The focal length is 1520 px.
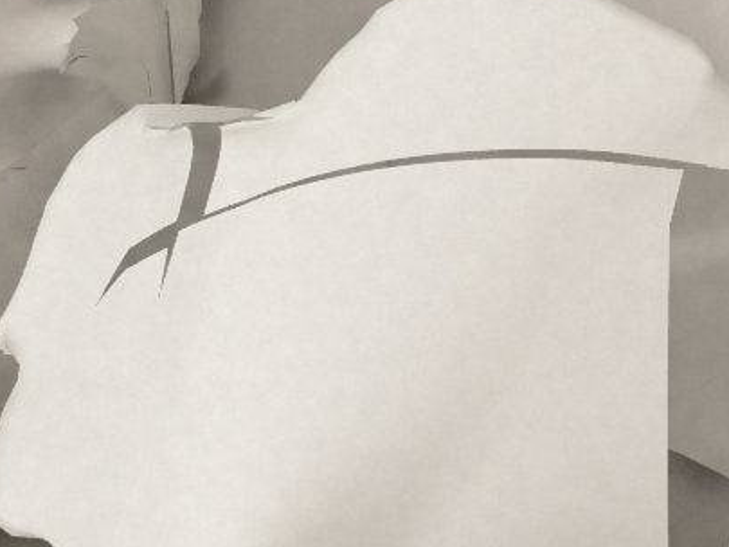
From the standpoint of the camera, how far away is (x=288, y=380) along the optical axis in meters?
0.17

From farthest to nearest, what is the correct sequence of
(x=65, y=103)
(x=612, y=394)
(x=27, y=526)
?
1. (x=65, y=103)
2. (x=27, y=526)
3. (x=612, y=394)

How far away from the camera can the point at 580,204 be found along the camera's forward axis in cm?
17.0

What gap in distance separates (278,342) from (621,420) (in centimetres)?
3.8

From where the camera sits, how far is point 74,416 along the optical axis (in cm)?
22.0

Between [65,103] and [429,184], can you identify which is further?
[65,103]

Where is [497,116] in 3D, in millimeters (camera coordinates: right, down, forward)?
(15, -18, 179)

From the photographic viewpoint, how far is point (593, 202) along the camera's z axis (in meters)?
0.17

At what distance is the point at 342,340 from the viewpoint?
0.17 metres

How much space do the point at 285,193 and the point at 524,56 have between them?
33mm

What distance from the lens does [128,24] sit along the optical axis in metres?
0.31

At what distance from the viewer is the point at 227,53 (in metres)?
0.37

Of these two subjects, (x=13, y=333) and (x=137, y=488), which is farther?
(x=13, y=333)

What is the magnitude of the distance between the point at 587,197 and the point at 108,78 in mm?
163

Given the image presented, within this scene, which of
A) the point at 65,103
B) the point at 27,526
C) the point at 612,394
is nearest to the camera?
the point at 612,394

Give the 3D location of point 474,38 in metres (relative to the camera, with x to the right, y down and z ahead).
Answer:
(0.013, -0.029, 0.187)

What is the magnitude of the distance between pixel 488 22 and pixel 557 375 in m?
0.05

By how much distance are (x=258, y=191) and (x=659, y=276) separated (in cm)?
5.2

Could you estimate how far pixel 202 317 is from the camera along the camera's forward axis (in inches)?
7.25

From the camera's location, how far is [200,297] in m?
0.19

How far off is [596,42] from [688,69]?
1.1cm

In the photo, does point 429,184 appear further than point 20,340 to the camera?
No

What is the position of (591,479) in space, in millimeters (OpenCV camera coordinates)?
(24, 22, 163)
